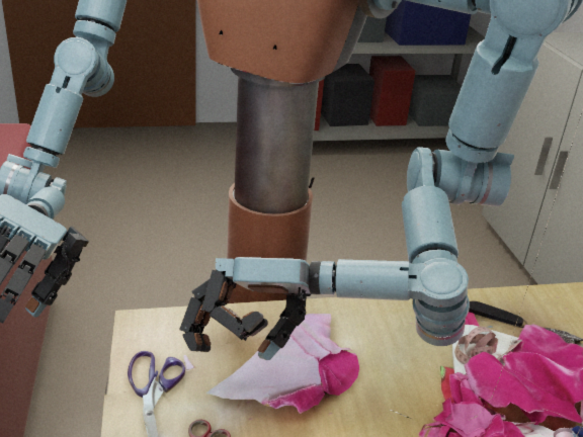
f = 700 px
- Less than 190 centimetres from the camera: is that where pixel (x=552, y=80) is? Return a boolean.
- False
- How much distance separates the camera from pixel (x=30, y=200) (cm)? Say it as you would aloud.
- One hundred eight centimetres
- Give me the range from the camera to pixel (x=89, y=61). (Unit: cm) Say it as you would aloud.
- One hundred twenty centimetres
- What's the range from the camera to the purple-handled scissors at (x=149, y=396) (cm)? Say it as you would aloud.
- Ninety-nine centimetres
